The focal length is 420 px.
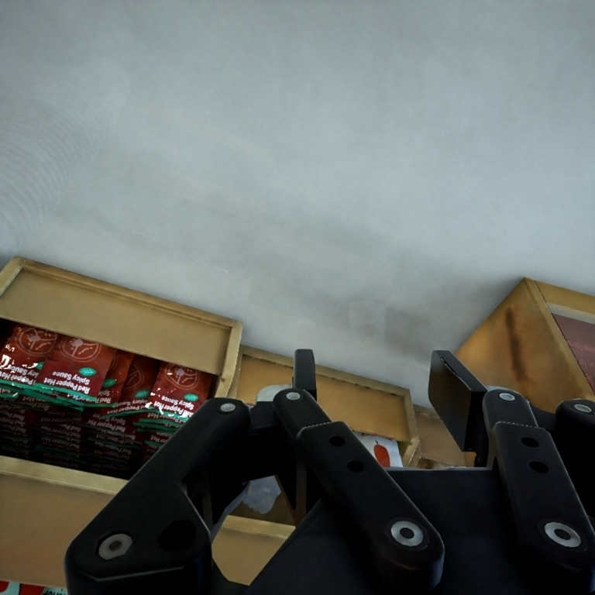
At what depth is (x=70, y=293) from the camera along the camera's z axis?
290mm

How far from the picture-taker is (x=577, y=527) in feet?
0.230

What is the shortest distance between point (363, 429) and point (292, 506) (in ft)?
0.789

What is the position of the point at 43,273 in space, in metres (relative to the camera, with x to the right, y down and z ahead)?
(-0.177, -0.016, 0.291)

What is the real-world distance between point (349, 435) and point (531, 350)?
21.2 centimetres

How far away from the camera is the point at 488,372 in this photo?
0.295 m

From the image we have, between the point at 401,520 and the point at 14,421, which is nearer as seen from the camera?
the point at 401,520

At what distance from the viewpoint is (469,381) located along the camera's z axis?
137 millimetres

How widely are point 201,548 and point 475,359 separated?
285 mm

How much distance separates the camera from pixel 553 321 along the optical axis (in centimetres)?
25.5

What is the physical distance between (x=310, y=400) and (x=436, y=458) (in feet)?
0.988

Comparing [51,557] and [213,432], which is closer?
[213,432]

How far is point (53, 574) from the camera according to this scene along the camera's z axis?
0.190 metres

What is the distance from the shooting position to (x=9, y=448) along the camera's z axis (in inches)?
12.82

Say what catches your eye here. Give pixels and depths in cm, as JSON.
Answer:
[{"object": "red sachet", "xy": [77, 372], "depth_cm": 26.3}]

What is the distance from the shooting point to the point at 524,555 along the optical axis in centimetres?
6.9

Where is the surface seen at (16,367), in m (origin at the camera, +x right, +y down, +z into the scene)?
(-0.175, 0.044, 0.261)

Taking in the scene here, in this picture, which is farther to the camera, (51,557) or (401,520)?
(51,557)
